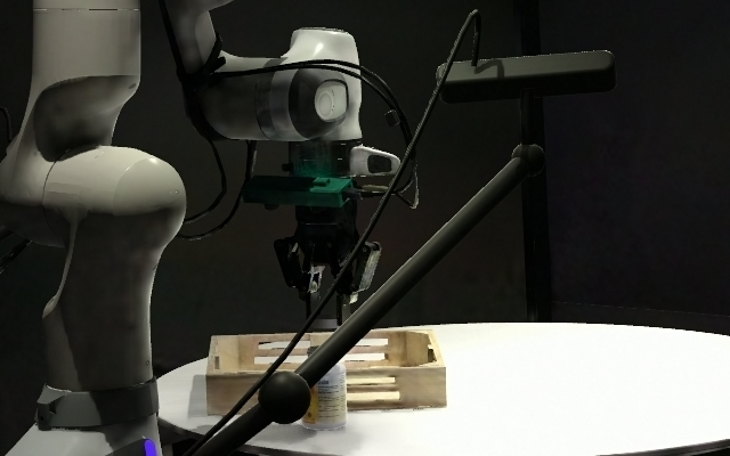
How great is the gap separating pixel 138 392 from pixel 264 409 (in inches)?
15.48

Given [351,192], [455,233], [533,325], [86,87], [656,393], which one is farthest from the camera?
[533,325]

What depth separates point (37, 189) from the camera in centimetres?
264.4

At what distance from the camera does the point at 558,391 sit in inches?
129.86

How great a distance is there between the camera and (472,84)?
2.518 meters

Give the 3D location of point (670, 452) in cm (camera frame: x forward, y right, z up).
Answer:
(296.2, 35.0, -25.7)

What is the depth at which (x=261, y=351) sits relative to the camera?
3472 mm

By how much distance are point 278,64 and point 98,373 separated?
51.6cm

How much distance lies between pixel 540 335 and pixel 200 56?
0.916m

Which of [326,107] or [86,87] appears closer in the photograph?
[86,87]

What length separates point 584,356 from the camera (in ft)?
11.601

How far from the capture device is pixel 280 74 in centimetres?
297.8

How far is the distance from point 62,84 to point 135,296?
229 millimetres

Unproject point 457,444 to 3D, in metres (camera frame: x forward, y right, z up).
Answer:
(3.009, 0.108, -0.252)

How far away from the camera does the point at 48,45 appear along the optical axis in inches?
103.00

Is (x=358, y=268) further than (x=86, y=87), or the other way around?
(x=358, y=268)

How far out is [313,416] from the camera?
310.2cm
